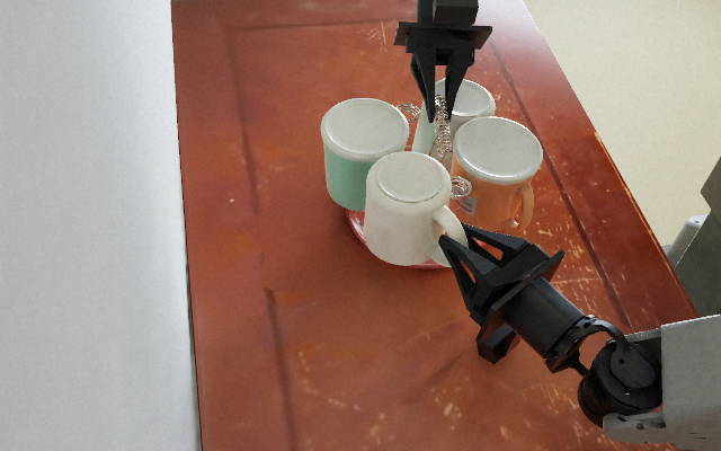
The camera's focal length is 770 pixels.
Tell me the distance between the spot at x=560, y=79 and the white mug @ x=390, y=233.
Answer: 492 mm
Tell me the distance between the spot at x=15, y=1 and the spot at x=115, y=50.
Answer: 241 mm
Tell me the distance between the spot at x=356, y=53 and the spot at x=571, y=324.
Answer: 599 mm
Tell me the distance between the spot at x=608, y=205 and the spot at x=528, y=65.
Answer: 281 mm
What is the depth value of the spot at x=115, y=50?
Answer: 481 mm
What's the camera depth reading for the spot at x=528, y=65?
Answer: 1159 mm
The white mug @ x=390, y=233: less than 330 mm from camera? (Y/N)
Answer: N
